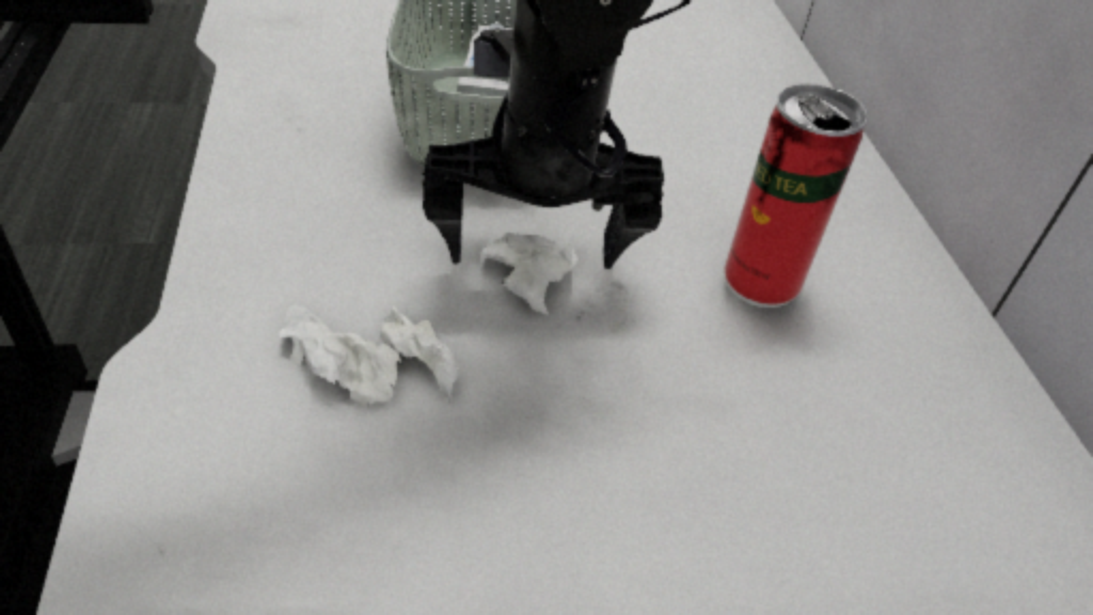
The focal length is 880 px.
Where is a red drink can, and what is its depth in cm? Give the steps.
Location: (782, 253)
Edge pixels: (747, 303), (831, 87)
Size in pixels = sqrt((831 - 747)^2 + (303 - 87)^2) = 232 px
Physical size: about 15.2 cm
Distance from the camera = focal length * physical size / size in pixels = 880 * 15.2 / 232 = 57.7 cm
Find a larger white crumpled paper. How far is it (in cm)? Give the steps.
Location: (336, 351)
Edge pixels: (279, 330), (394, 383)
Size in pixels = sqrt((394 - 279)^2 + (383 - 330)^2) = 127 px
Physical size: about 8.2 cm
Distance from the camera = focal length * physical size / size in pixels = 880 * 8.2 / 127 = 56.8 cm
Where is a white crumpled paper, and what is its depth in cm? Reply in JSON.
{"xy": [528, 255], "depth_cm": 61.5}
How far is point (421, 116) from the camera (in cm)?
65.5
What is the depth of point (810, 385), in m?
0.572
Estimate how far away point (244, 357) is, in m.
0.550
